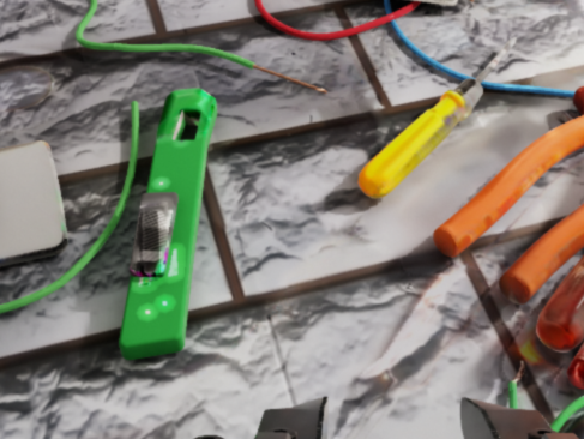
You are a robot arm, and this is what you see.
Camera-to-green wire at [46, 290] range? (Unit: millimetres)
Somewhere near 378 mm.

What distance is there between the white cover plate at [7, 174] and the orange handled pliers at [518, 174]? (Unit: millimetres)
My estimate is 234 mm.

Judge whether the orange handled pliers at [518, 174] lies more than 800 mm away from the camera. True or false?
False

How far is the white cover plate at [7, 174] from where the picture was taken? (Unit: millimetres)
That's 419 mm.

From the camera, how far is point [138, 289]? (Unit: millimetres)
Roughly 369 mm from the viewpoint.

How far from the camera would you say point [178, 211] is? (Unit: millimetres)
Approximately 394 mm.

